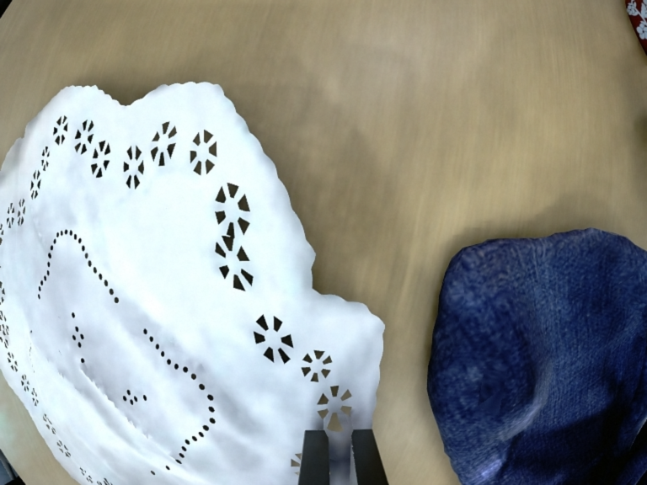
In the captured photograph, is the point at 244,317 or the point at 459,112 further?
the point at 459,112

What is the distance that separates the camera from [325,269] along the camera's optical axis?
0.333ft

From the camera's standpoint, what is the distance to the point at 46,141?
0.283 ft

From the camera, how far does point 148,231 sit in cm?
8.2

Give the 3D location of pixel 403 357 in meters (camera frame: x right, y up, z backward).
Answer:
(0.030, -0.043, -0.105)

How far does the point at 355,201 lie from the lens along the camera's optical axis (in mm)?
99

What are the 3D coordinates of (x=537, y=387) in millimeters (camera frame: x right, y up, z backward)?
(82, -55, -85)

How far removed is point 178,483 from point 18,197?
15.7 centimetres

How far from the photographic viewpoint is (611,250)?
3.18 inches

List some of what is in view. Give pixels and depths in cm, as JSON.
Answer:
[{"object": "white scalloped paper placemat", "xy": [269, 424], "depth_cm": 8.1}]

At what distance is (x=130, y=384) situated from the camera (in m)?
0.087

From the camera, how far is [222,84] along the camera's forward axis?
0.095 meters

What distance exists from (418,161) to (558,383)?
0.121m

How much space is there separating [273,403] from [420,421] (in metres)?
0.068

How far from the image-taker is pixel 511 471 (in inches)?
3.99

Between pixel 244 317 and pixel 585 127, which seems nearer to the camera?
pixel 244 317

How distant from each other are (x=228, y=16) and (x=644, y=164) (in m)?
0.224
